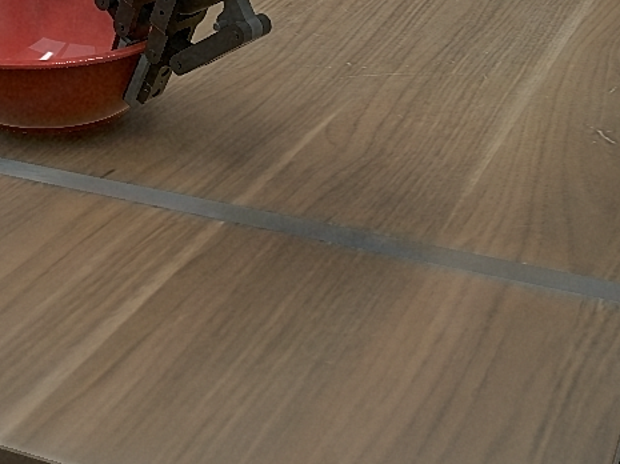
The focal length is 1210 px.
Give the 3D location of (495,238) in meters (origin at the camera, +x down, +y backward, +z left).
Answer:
(0.003, -0.618, -0.094)

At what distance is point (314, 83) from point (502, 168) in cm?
17.1

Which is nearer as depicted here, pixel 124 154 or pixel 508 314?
pixel 508 314

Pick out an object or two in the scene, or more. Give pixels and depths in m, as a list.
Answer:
- bowl (70, 87): 0.673 m

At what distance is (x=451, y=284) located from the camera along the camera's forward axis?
57.4 centimetres

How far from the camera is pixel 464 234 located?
62.1 cm

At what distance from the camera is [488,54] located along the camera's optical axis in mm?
874

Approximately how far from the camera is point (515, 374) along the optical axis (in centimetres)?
50.9

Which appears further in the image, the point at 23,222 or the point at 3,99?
the point at 3,99

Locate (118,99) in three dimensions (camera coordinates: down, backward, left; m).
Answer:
(-0.077, -0.700, 0.112)

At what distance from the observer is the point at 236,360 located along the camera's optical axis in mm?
512

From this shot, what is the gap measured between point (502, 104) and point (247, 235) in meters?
0.247

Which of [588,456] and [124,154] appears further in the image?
[124,154]

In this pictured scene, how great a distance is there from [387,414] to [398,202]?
7.63 inches

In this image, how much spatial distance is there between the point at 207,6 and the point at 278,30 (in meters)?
0.275

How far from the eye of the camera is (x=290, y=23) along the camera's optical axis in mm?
928

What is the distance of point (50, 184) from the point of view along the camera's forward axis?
0.661 meters

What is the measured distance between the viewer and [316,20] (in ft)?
3.070
